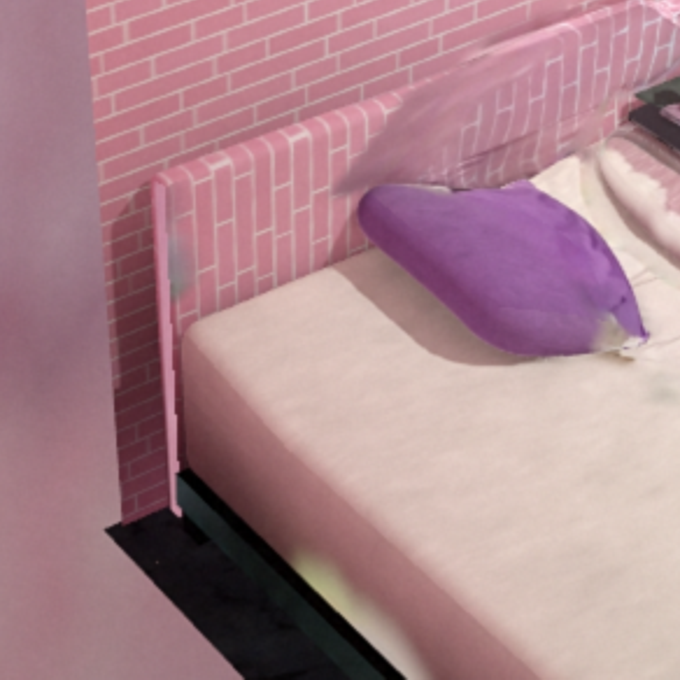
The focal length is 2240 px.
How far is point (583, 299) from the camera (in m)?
4.302
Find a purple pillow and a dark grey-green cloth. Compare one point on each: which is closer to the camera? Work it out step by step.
Purple pillow: pixel (511, 280), depth ≈ 426.0 cm
Dark grey-green cloth: pixel (660, 96), depth ≈ 475.5 cm
Compare the depths: 426.0 < 475.5
Answer: purple pillow
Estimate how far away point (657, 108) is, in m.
4.717
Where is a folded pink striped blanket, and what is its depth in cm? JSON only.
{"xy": [657, 187], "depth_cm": 455.3}
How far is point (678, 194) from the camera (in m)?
4.521
